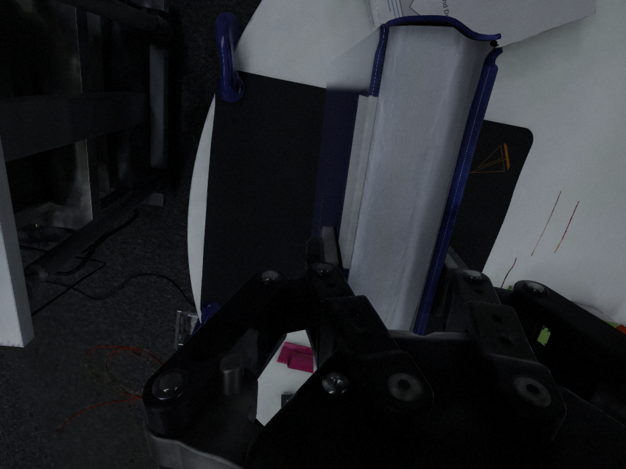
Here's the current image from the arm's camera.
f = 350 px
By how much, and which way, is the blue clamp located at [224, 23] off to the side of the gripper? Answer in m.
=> Left 0.129 m.
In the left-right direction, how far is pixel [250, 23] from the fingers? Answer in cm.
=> Left 10.2 cm.
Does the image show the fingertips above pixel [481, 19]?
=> No.
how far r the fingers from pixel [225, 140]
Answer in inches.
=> Approximately 13.7 in.
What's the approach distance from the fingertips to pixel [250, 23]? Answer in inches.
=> Approximately 12.8 in.
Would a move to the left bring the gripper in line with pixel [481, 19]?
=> No.
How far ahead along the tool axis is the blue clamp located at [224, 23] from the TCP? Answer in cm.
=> Approximately 30.9 cm.
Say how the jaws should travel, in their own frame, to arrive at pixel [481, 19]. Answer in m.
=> Right 0.157 m, up 0.127 m, forward 0.303 m.
